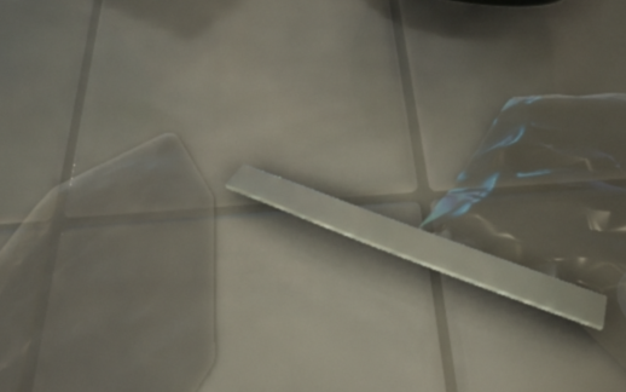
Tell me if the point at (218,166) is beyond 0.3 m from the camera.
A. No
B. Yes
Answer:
A
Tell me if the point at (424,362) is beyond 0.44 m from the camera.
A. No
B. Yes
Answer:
A
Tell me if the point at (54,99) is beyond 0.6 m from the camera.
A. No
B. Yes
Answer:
A
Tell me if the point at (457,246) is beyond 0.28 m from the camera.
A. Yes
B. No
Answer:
B
